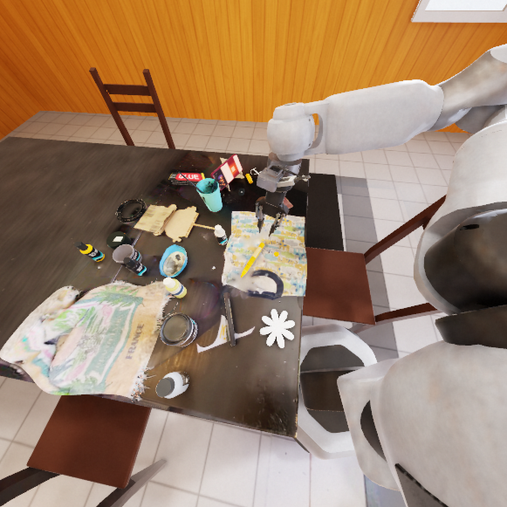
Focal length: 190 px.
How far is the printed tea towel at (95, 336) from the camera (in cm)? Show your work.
Physical span ≈ 39.7 cm
Edges: (14, 331), (156, 341)
Span in the image = √((156 - 14)² + (341 - 331)²) = 142 px
Depth = focal length · physical span / span in the image = 190 · 39.7 / 142 = 53.1 cm
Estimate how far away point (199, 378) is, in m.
0.47
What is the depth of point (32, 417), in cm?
106.4
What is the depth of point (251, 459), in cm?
96.3
